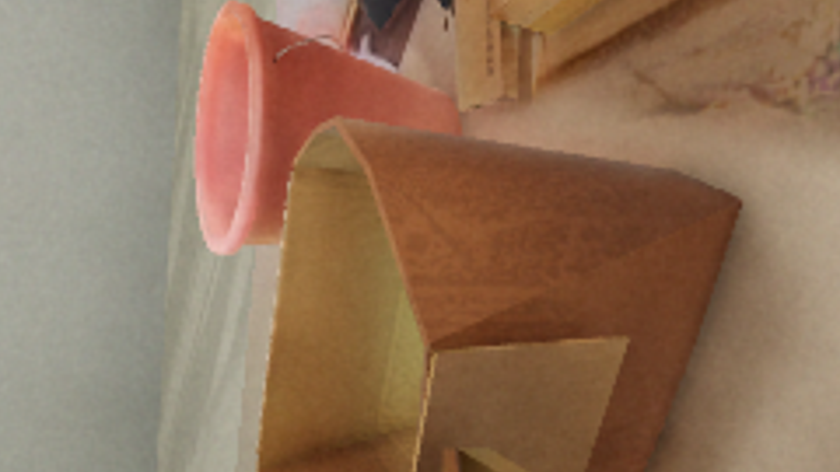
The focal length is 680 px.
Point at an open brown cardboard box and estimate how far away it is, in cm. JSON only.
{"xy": [537, 281], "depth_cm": 37.5}
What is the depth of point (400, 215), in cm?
35.0
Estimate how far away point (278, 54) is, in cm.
68.0
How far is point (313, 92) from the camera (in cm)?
70.7
